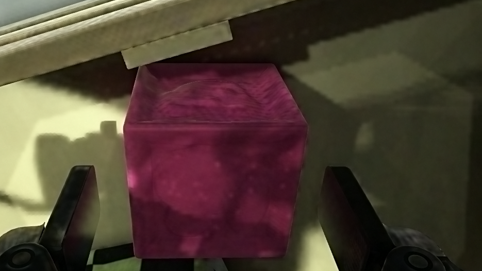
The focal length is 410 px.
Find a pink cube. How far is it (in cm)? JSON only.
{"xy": [220, 133], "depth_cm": 11.9}
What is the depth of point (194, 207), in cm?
13.5
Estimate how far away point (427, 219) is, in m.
0.20
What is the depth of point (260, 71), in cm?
15.9
